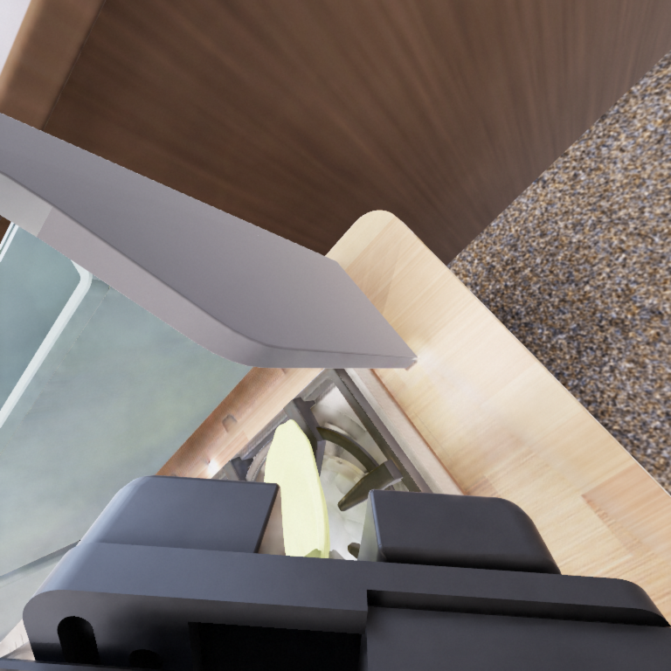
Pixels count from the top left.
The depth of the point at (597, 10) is 437 mm.
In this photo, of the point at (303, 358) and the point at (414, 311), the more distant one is the point at (414, 311).
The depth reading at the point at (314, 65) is 300 mm.
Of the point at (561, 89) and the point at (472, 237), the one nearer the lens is the point at (561, 89).
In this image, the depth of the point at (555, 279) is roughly 665 mm.
